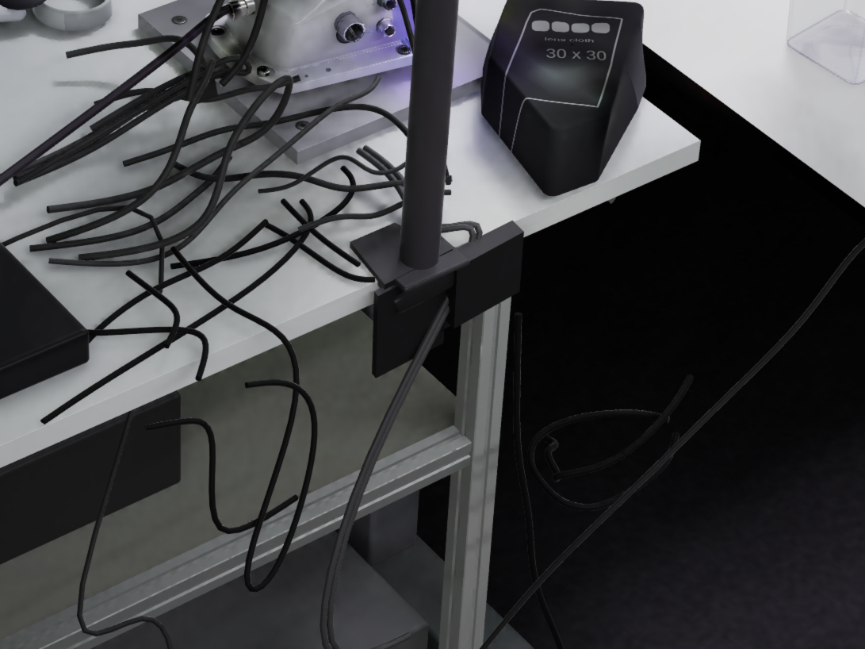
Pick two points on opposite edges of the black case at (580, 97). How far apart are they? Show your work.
Physical size ≈ 14.6 cm
Endpoints: (480, 89), (639, 103)
Size in pixels = √((639 − 480)² + (103 − 89)²) = 160 px
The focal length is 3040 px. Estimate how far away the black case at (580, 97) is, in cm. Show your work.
Depth = focal length × physical size ÷ size in pixels = 3040 × 14.6 ÷ 160 = 277.4 cm
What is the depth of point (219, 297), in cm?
254.5
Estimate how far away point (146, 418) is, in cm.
273.8
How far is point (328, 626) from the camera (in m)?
2.693
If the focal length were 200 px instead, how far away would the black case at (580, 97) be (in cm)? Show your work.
Depth = focal length × physical size ÷ size in pixels = 200 × 14.6 ÷ 160 = 18.2 cm
